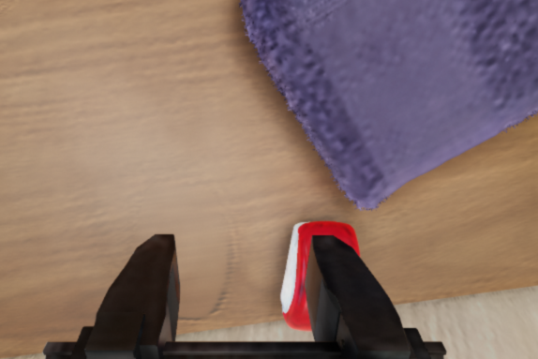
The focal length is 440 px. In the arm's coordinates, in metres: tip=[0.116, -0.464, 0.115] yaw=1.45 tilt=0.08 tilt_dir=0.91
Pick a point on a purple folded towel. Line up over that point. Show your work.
Purple folded towel: pixel (436, 35)
Where the gripper would land: (234, 180)
Gap right in the picture ≈ 0.067 m
Gap up in the picture ≈ 0.063 m
Picture right, in the arm's axes = (cos(yaw), sin(yaw)) = (cos(1.45), sin(1.45)) = (0.121, 0.993)
Picture up, in the arm's axes = (-sin(yaw), cos(yaw)) = (-0.993, 0.121)
Move = gap right * picture right + gap up * picture up = 0.067 * (0.121, 0.993) + 0.063 * (-0.993, 0.121) = (-0.054, 0.074) m
Target = tip + move = (0.116, -0.464) + (-0.054, 0.074) = (0.062, -0.390) m
Distance to move = sqrt((-0.054)^2 + 0.074^2) = 0.092 m
Lined up before the move (within 0.02 m)? 0.092 >= 0.02, so no
